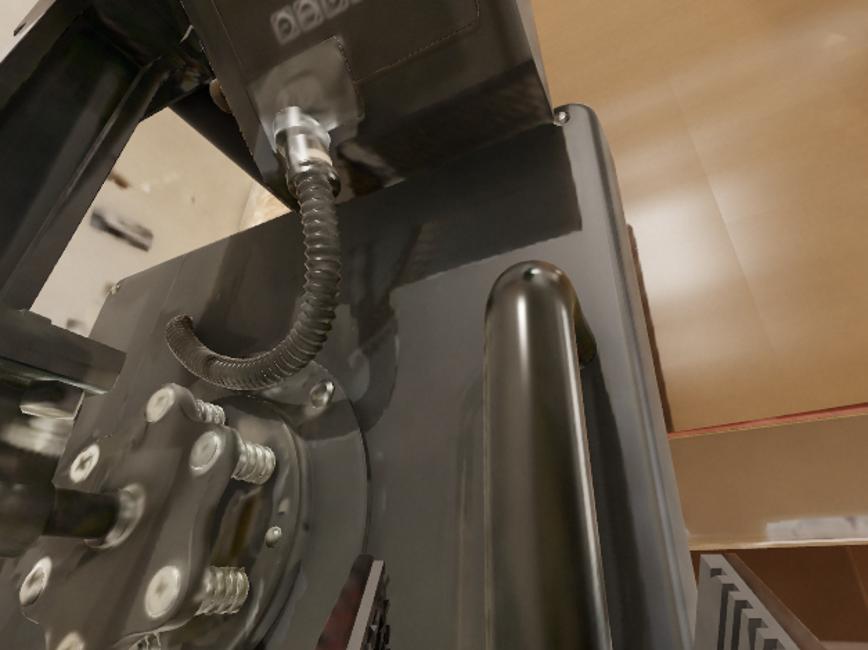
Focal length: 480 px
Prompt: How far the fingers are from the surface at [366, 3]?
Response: About 21.0 cm.

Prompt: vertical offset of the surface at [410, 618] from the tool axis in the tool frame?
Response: Down: 5.3 cm.

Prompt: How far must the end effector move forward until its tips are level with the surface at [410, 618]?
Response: About 6.0 cm.

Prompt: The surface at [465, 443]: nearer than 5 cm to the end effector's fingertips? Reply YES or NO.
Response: NO.

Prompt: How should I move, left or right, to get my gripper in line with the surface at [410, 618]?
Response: Left.

